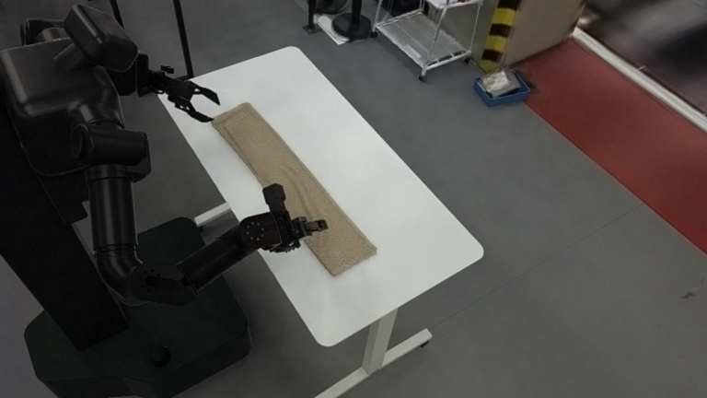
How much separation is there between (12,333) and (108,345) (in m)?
0.634

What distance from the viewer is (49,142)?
1.197 metres

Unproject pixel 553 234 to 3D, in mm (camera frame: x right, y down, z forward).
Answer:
(1004, 178, 2764)

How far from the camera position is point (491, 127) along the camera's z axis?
3.232 meters

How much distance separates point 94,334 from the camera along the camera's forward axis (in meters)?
1.868

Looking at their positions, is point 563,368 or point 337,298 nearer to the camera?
point 337,298

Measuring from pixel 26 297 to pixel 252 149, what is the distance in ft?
4.217

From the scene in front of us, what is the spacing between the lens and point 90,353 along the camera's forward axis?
74.41 inches

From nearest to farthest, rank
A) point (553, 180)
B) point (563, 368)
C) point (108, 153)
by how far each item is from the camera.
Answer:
point (108, 153) < point (563, 368) < point (553, 180)

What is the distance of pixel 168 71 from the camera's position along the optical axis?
5.621 ft

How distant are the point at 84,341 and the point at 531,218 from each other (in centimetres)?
209.1

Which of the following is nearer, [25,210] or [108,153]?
[108,153]

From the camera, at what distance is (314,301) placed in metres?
1.551

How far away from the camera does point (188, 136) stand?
1912 mm

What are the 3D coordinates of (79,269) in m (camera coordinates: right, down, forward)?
(-0.798, 0.205, 1.607)

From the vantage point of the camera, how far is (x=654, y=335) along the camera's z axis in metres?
2.445

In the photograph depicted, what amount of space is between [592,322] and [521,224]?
57.9cm
